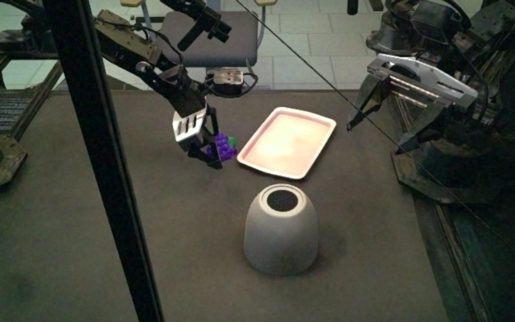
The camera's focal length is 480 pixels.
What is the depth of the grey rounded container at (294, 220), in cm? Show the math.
Physical size ≈ 14.6 cm
Edges: (280, 183), (280, 276)
Size in the image = 276 − 183 = 93 px
Depth = focal length × physical size / size in the image = 480 × 14.6 / 93 = 75.4 cm
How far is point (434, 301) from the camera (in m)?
0.72
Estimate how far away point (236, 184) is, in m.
0.92
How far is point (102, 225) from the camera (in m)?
0.85
